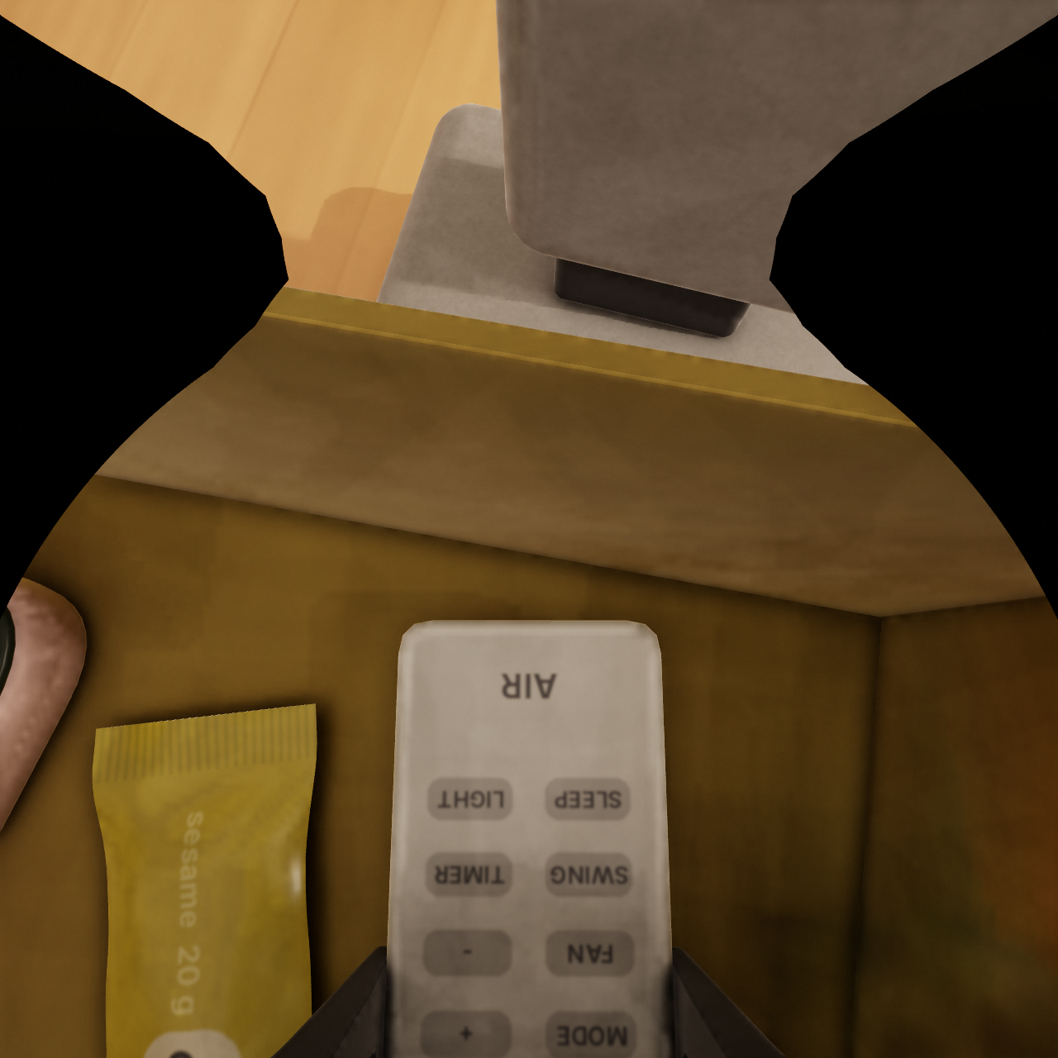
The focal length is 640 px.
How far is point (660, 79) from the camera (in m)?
0.205
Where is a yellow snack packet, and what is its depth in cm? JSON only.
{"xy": [235, 885], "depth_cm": 14.0}
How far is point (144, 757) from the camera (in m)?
0.151
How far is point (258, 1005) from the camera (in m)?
0.137
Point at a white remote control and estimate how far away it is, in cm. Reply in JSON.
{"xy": [536, 753], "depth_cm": 10.9}
